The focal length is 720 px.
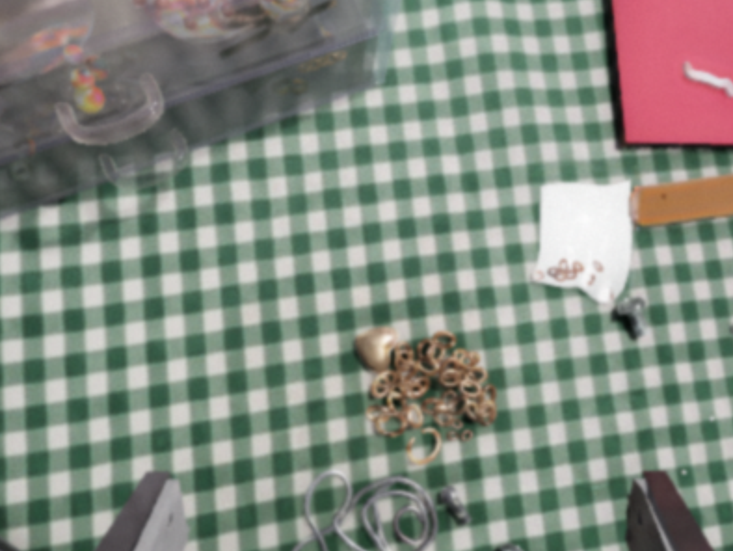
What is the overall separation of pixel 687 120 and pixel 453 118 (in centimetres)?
10.3

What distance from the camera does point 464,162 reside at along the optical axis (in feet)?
0.993

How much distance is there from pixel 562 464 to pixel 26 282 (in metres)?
0.218

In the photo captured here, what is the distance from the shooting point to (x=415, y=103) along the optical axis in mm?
306

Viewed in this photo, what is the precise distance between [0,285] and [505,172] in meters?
0.203

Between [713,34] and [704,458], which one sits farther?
[713,34]

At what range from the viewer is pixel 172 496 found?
135 millimetres

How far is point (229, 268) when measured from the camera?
0.288m

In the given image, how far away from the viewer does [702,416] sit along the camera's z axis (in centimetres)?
28.9

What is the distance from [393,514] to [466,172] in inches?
5.56

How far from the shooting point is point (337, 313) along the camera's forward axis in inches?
11.31

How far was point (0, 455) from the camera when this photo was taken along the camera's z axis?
0.270 m

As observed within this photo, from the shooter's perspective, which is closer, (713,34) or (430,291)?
(430,291)

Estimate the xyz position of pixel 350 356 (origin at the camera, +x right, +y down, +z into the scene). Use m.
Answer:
(-0.006, 0.032, 0.285)

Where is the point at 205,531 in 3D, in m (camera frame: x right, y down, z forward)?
(-0.059, 0.094, 0.269)

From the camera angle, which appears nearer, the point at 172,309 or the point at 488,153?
the point at 172,309

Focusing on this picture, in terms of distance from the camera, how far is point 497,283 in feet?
0.964
